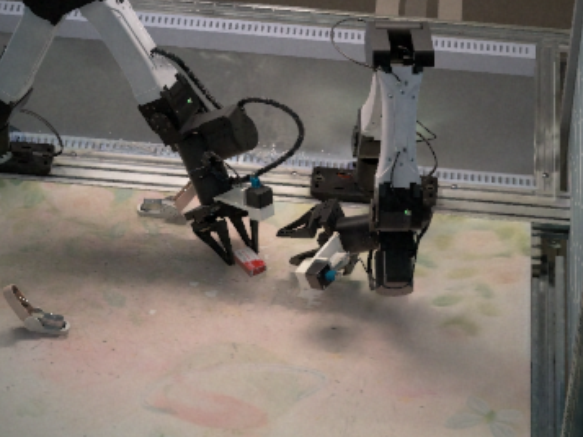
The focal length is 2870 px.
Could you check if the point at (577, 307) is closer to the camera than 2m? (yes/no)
no
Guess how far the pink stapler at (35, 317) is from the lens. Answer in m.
4.20m
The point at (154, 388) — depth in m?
4.12m
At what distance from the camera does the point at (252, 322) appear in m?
4.26m
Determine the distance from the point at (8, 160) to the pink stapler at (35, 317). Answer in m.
0.41m
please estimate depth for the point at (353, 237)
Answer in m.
4.26m
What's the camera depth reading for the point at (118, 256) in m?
4.37m
